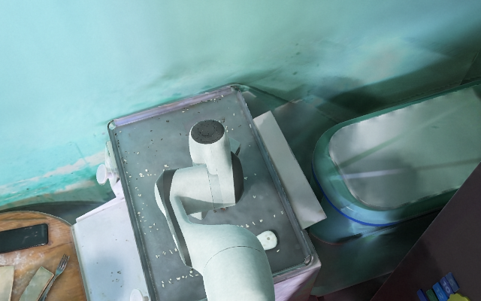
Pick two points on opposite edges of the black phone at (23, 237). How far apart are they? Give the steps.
Actual size: about 7.4 cm
Edges: (22, 227), (26, 249)
Size in pixels = sqrt((26 - 22)^2 + (249 - 227)^2) = 22 px
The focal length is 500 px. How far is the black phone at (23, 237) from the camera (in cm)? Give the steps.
Depth = focal length * actual size / size in pixels = 500 * 7.4 / 22 = 168.2 cm
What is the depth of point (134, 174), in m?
1.40
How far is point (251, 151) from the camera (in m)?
1.43
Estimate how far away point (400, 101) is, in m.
2.09
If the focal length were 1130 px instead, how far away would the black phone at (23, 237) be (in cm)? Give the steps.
Depth = focal length * actual size / size in pixels = 1130 * 7.4 / 22 = 380.1 cm
